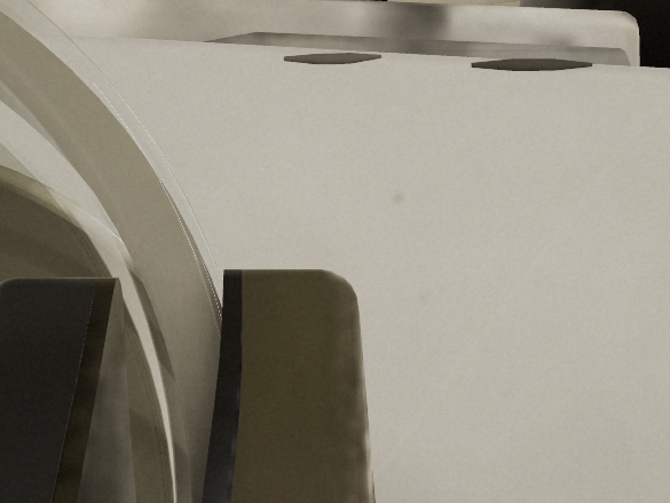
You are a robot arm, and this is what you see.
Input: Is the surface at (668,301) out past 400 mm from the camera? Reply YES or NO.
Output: NO.
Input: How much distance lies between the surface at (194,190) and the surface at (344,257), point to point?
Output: About 30 mm apart.
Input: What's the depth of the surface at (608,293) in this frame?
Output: The surface at (608,293) sits about 243 mm away.
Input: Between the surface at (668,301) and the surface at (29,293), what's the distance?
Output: ~186 mm
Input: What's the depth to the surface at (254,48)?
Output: I'd say 257 mm.
